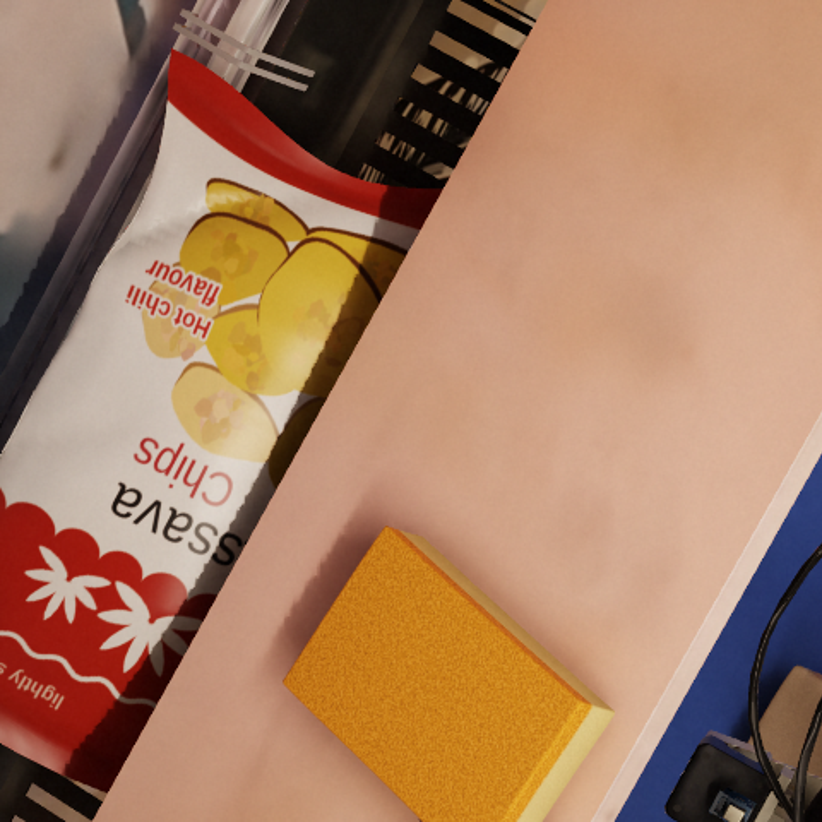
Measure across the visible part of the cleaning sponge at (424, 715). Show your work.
Actual size ≈ 7.2 cm
Edge pixels: (373, 773), (512, 620)
Apparent size = √((512 - 373)² + (773 - 620)²) = 207 px
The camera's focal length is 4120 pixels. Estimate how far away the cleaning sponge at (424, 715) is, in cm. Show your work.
Distance from the camera = focal length × actual size / apparent size = 4120 × 7.2 / 207 = 143.3 cm
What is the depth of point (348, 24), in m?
1.574
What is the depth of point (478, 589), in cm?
143.8
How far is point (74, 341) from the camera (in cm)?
154.4
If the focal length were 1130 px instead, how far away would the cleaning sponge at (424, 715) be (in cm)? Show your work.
Distance from the camera = focal length × actual size / apparent size = 1130 × 7.2 / 207 = 39.3 cm
